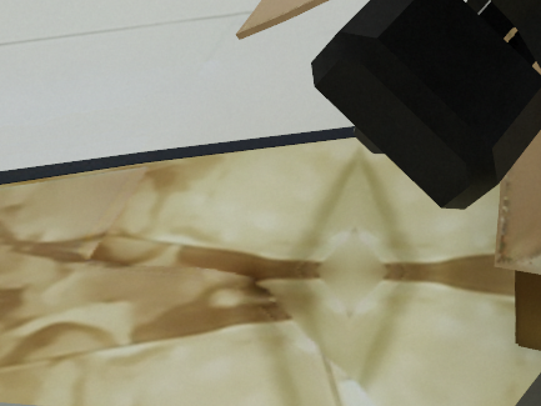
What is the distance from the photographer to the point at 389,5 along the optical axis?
0.373 meters

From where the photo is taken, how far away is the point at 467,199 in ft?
1.239

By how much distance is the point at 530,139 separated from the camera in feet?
1.247

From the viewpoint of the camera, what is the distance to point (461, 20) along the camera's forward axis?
14.81 inches

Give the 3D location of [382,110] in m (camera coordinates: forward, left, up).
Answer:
(0.370, -0.031, 0.026)

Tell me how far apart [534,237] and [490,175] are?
0.775ft

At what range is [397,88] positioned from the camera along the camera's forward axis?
0.363 meters

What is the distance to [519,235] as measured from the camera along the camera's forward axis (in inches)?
23.53

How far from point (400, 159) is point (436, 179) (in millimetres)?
12

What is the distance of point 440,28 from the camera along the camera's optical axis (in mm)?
372

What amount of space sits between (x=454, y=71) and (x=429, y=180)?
3.2 centimetres

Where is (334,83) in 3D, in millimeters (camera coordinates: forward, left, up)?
(375, -18, 34)

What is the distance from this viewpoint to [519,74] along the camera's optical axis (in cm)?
37.7

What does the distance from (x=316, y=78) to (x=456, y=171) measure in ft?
0.159

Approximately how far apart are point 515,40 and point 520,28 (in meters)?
0.196

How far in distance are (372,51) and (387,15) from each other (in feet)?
0.045

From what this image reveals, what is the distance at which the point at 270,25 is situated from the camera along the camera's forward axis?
2.105 ft

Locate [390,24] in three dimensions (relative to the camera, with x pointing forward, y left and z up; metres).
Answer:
(0.365, -0.033, 0.049)
